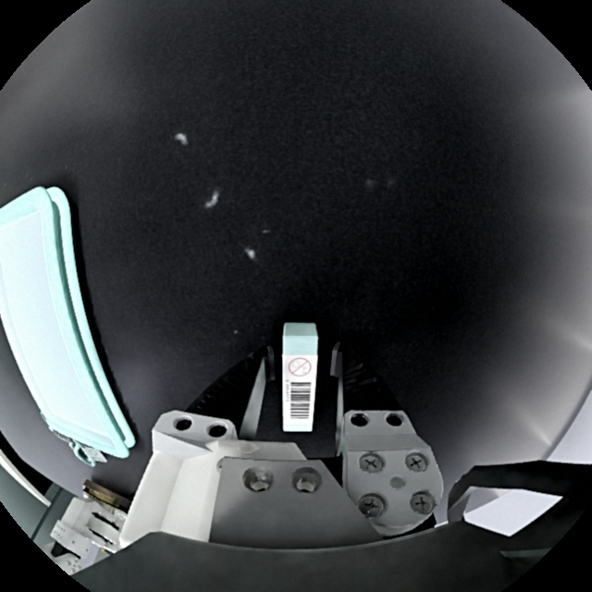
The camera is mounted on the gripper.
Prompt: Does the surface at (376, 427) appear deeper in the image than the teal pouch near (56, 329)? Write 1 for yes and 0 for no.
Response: 0

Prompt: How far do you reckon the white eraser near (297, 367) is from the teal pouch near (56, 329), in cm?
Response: Roughly 15.0 centimeters.

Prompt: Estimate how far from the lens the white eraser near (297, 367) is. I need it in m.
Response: Looks like 0.107 meters.

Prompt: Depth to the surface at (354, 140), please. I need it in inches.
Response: About 3.6 inches from the camera.

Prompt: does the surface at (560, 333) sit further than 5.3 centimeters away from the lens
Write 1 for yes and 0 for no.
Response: 1

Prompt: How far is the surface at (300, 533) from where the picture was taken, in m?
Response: It's about 0.024 meters away.

